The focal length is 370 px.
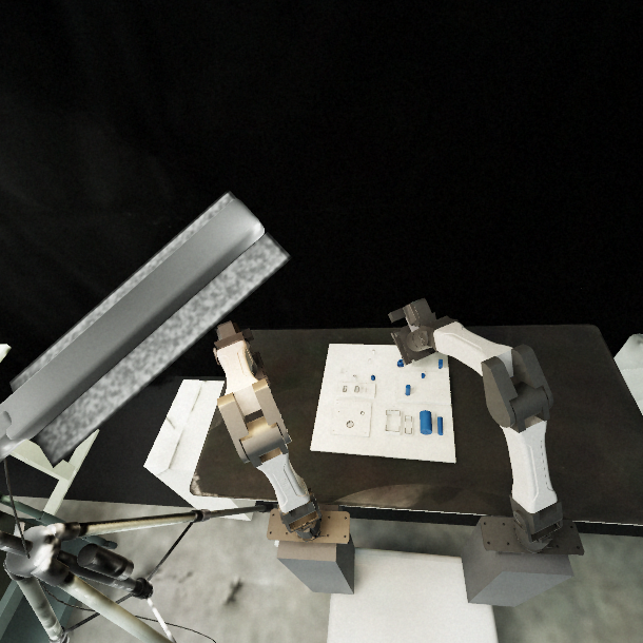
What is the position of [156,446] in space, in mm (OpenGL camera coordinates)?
(-590, -453, -1316)

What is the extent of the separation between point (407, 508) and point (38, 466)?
5.794 ft

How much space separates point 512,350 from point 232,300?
1.655ft

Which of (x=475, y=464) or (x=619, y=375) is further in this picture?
(x=619, y=375)

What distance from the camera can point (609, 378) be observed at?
104.7cm

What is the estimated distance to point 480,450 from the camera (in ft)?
3.146

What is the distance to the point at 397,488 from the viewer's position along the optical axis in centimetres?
92.2

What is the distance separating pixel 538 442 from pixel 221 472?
78.3 centimetres

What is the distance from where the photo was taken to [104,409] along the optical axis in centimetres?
44.8

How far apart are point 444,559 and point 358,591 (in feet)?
1.012

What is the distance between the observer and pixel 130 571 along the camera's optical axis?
2.498 ft

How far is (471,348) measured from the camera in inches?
28.43

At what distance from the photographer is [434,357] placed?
1.177 metres

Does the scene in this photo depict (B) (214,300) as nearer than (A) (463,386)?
Yes

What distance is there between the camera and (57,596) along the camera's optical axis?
1.407 meters

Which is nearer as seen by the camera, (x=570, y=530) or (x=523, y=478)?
(x=523, y=478)

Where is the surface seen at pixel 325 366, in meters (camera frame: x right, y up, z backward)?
(0.011, -0.154, -1.225)
